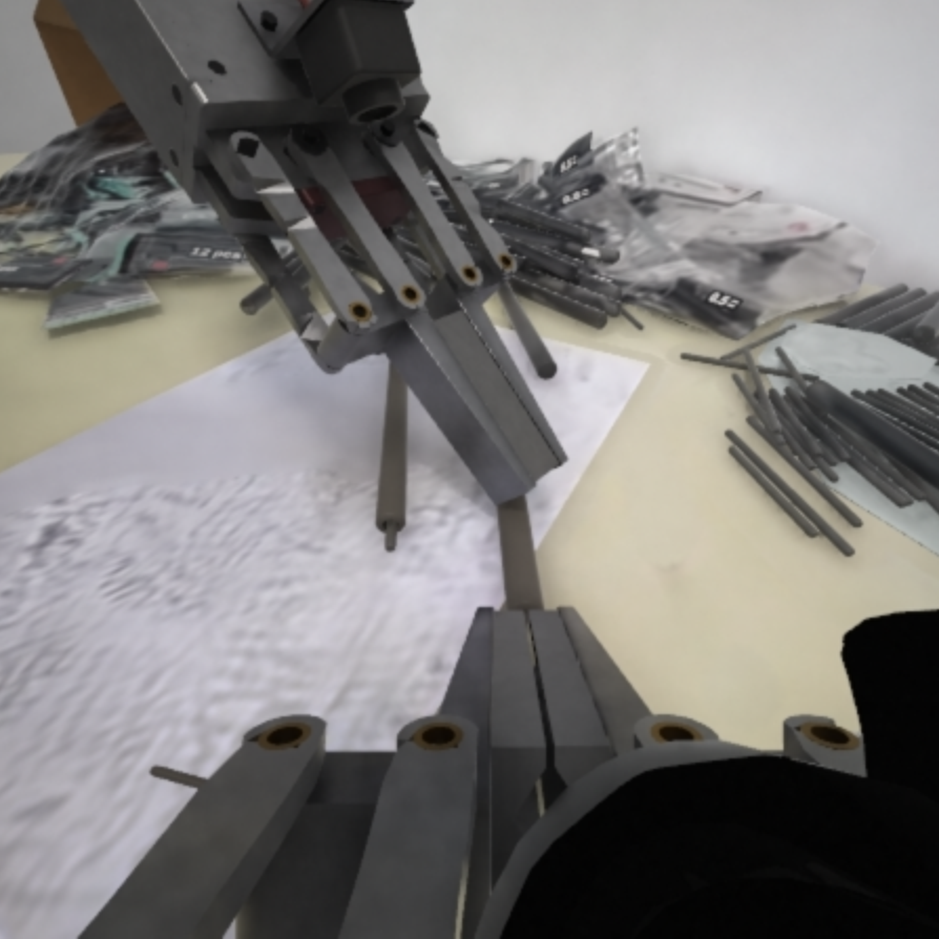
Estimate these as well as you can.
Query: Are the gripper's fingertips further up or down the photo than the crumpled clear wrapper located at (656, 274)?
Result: In the photo, the gripper's fingertips appear further down.
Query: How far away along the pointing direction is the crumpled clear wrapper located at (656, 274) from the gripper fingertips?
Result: Looks like 235 mm.
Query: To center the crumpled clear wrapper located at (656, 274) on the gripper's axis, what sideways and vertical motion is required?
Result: Roughly 107 mm to the right and 179 mm up.
